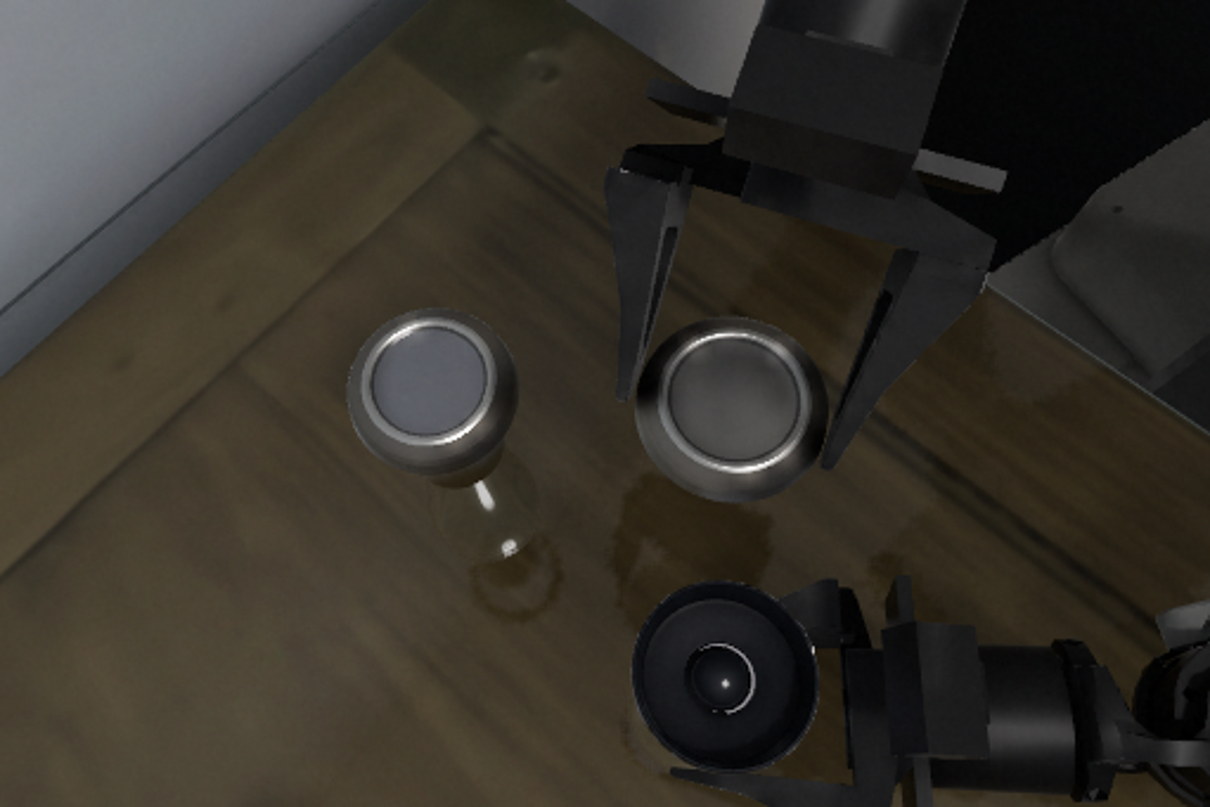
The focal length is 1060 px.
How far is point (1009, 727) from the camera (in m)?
0.408
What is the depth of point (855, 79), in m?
0.236
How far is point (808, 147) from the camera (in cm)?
24.3
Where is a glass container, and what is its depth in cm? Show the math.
Location: (751, 675)
Edges: (723, 580), (723, 773)
Apparent size = 773 − 580 = 193 px
Physical size ≈ 5.9 cm
Depth = focal length × physical size ÷ apparent size = 1060 × 5.9 ÷ 193 = 32.4 cm
